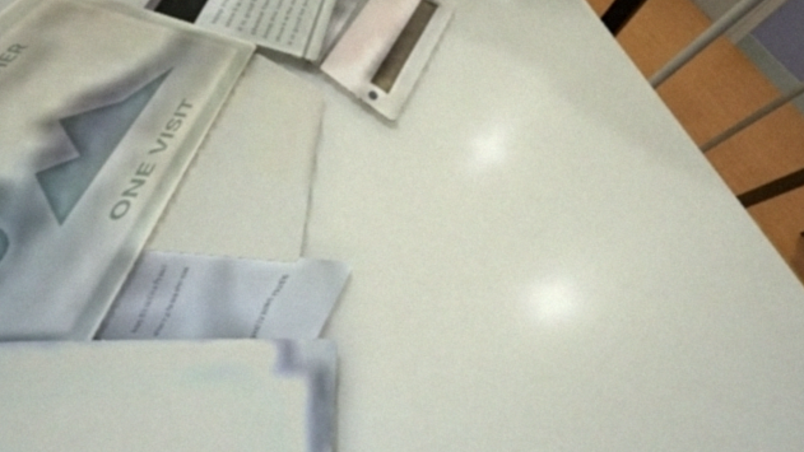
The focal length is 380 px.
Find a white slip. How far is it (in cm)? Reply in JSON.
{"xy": [227, 177], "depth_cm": 8.5}
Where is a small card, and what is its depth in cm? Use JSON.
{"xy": [390, 28], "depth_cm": 13.3}
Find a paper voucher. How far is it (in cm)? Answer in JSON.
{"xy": [94, 115], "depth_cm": 8.3}
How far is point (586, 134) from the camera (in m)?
0.138
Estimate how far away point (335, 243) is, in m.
0.087
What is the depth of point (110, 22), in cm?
9.9
